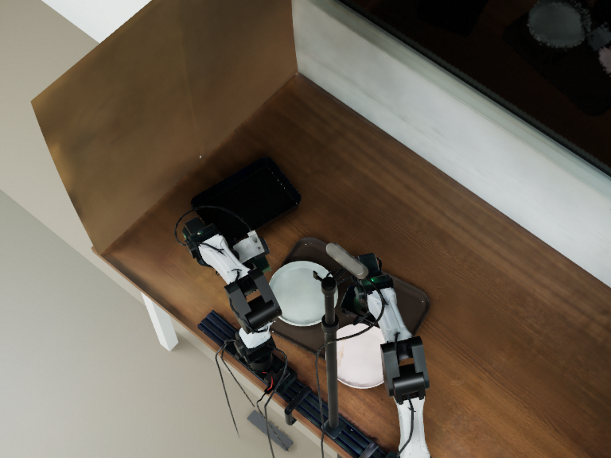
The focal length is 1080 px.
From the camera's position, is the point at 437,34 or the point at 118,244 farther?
the point at 118,244

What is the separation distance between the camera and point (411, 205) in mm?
3001

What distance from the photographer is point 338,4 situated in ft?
9.39

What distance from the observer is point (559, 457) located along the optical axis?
2654 millimetres

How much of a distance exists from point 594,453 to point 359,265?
1.09 m

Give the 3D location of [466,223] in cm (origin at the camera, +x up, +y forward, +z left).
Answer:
(1.4, 296.9, -44.3)

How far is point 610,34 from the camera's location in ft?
7.32

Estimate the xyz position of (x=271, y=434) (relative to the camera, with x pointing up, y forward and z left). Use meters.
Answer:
(-0.654, 3.433, 0.108)

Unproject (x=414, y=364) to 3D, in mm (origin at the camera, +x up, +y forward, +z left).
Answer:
(-297, 2364, -238)

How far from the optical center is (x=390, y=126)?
307.5 cm

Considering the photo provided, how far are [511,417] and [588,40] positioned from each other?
97.0 centimetres

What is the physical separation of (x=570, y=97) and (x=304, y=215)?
0.84m

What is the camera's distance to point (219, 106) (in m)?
2.99

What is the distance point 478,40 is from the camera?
2560 millimetres

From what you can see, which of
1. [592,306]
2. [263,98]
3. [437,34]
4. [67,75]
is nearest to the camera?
[67,75]

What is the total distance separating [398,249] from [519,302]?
0.35m

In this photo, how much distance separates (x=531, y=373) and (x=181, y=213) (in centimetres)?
104.1

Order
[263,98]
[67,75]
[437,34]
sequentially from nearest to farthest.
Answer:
1. [67,75]
2. [437,34]
3. [263,98]

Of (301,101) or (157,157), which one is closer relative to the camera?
(157,157)

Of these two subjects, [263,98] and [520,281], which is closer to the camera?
[520,281]

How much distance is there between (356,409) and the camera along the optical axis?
272.6 centimetres

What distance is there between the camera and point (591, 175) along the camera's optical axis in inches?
102.89

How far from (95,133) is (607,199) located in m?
1.24
